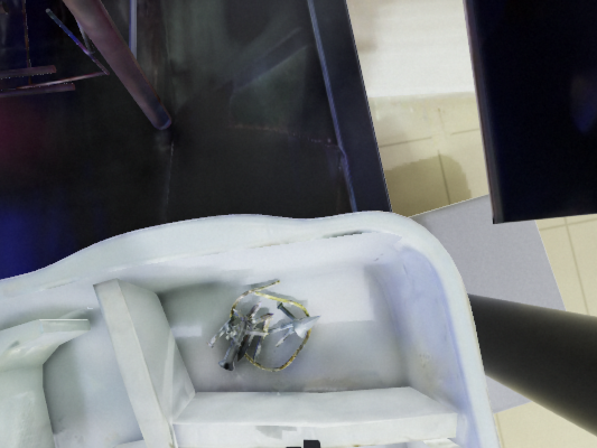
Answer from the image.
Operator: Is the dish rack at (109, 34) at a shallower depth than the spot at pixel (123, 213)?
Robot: yes
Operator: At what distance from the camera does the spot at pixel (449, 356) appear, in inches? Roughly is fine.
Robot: 8 inches
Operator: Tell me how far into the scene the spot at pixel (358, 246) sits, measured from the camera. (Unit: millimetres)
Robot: 218 millimetres
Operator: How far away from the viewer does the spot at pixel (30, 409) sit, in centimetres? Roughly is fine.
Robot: 23 centimetres
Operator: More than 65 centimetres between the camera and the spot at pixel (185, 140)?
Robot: no
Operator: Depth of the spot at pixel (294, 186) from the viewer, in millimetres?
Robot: 268 millimetres
